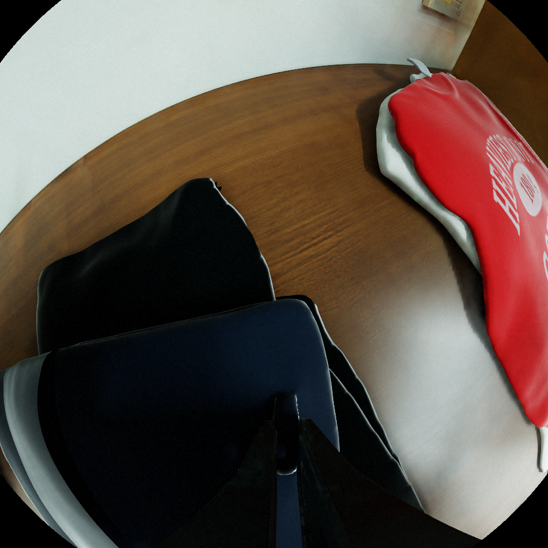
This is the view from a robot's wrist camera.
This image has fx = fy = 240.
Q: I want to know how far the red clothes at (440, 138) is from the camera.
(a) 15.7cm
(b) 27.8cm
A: a
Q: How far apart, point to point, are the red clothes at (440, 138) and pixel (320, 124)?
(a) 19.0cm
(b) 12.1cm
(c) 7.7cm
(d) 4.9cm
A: b
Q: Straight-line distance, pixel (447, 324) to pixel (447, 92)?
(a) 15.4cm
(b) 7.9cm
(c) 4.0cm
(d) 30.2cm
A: d
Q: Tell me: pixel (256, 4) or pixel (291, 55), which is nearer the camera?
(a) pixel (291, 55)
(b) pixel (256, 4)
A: b
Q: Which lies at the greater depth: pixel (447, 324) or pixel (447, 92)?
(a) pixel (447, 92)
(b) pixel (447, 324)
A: a
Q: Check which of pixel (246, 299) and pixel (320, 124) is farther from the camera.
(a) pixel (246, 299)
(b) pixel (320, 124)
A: b
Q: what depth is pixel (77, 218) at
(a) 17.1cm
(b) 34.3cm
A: a
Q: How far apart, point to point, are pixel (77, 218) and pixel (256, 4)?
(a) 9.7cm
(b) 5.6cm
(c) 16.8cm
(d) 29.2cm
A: d
